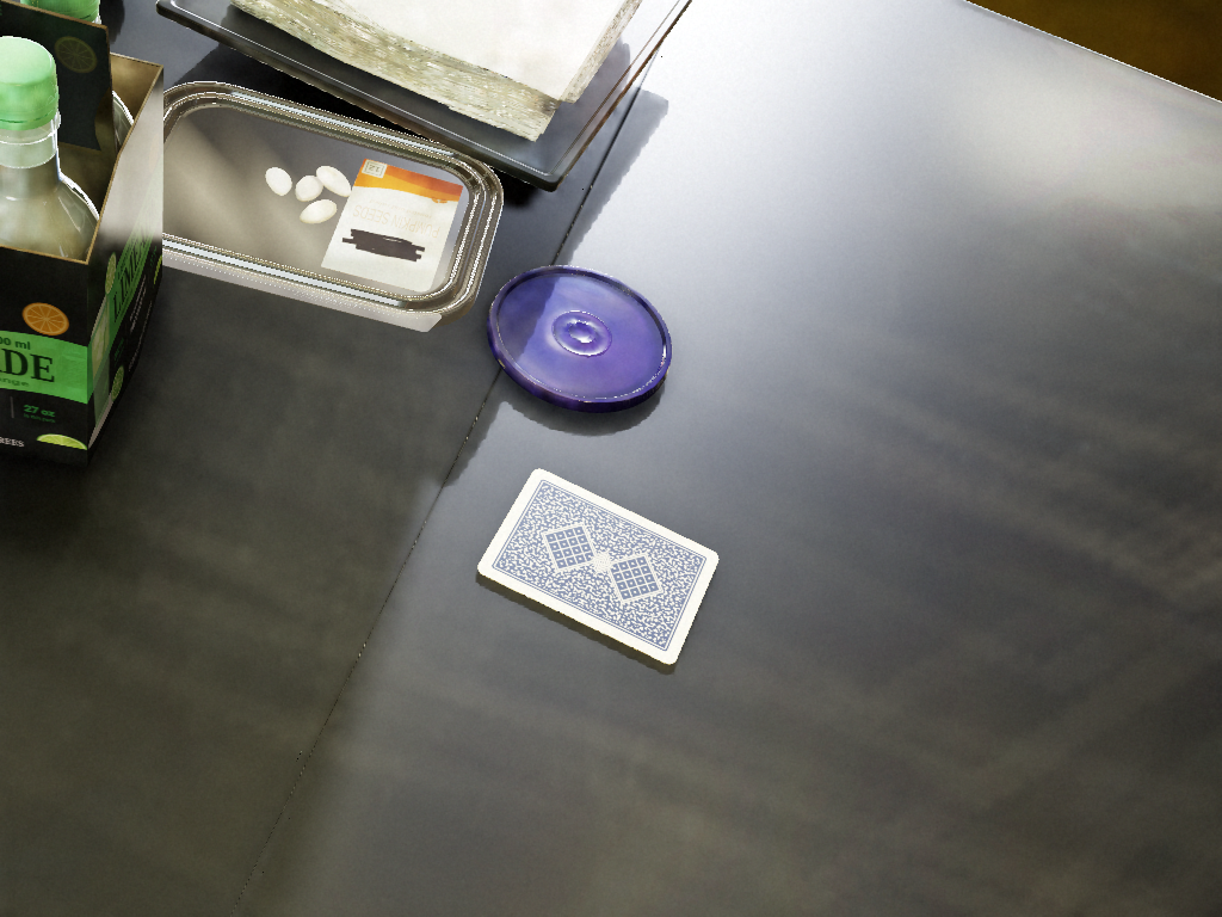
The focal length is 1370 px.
Depth reading at the shallow plastic container at pixel 409,210?
About 67.0cm.
Tell me how far into the scene the round lid at pixel 538,345 sits, measured from the camera.
About 63.4cm.
How wide does the round lid at pixel 538,345 measure?
About 8.9cm.
I'd like the distance from the camera to the single playing card at pixel 581,568.
About 56.6cm.
I'm curious how long the single playing card at pixel 581,568 is.
About 8.9cm.
how far is it the single playing card at pixel 581,568 to the black tray at pixel 543,159
About 21.7cm.
